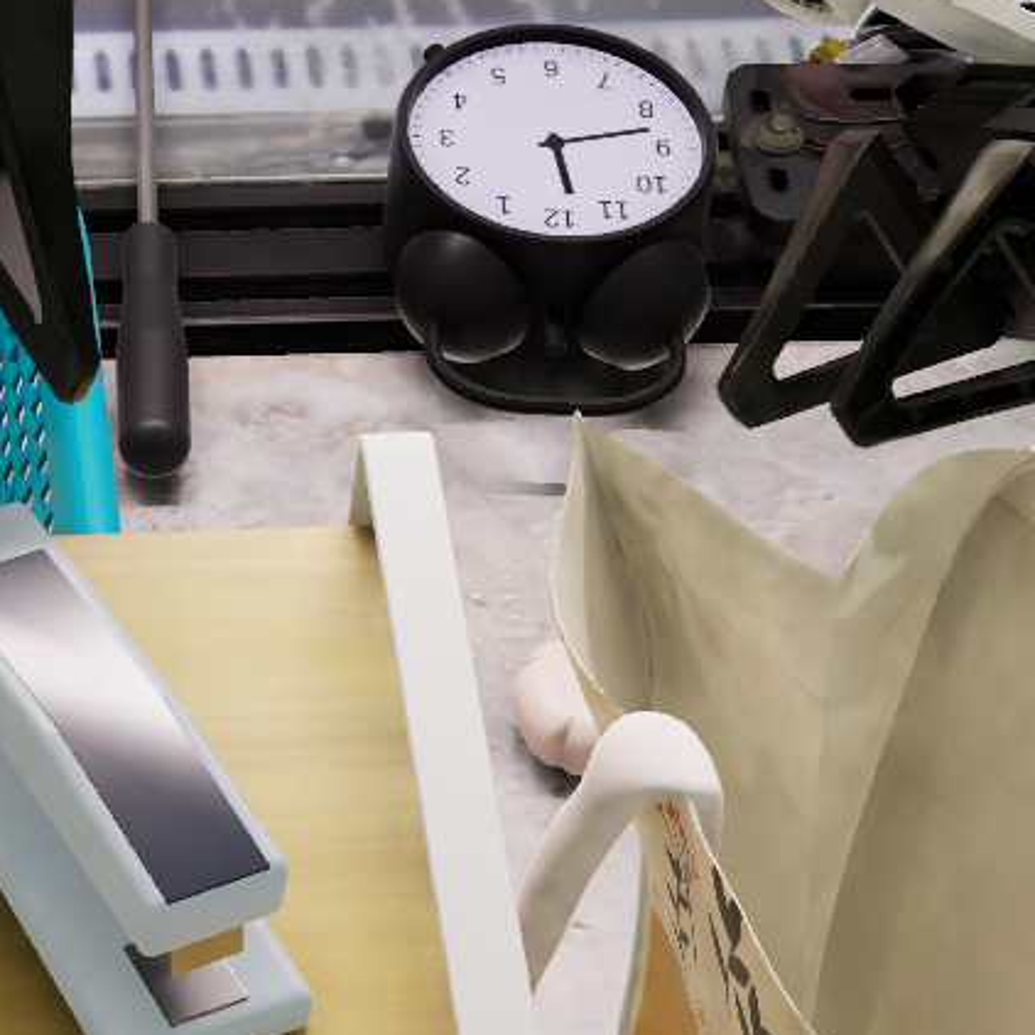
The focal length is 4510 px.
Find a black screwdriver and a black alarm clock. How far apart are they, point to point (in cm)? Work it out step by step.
Black screwdriver: pixel (160, 420), depth ≈ 126.8 cm
Black alarm clock: pixel (511, 187), depth ≈ 130.4 cm
Gap in the image plane ≈ 12.2 cm
Depth gap = 130.4 − 126.8 = 3.6 cm
Total distance = √(gap in the image plane² + depth gap²) = √(12.2² + 3.6²) = 12.7 cm
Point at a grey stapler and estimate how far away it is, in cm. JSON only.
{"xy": [153, 862], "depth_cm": 71.0}
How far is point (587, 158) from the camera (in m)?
1.314
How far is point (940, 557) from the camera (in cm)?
92.7
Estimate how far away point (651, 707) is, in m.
0.978
